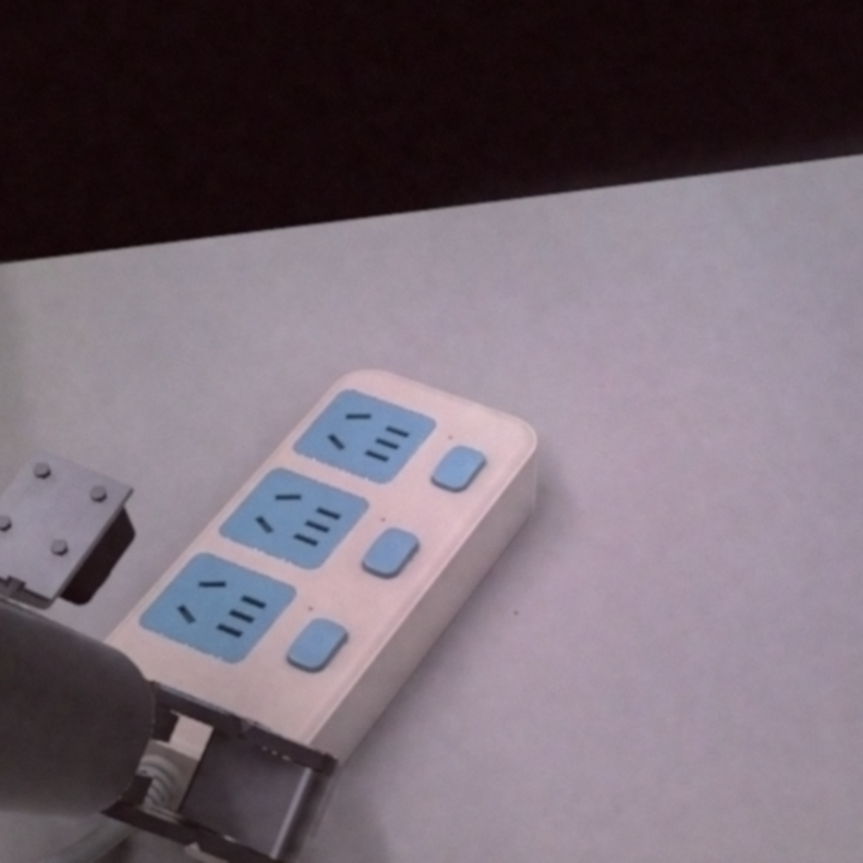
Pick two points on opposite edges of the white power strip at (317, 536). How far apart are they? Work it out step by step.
Actual span ≈ 7.4 cm
Edge pixels: (245, 482), (444, 632)
Span in the image = sqrt((444 - 245)^2 + (632 - 482)^2) = 249 px
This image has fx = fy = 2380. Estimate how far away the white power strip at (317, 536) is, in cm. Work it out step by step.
Distance = focal length * actual span / span in the image = 2380 * 7.4 / 249 = 70.7 cm
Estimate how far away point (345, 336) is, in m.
0.807
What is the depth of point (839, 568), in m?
0.727
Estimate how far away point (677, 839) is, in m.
0.646
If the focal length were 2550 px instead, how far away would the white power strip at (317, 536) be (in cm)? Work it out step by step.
Distance = focal length * actual span / span in the image = 2550 * 7.4 / 249 = 75.8 cm
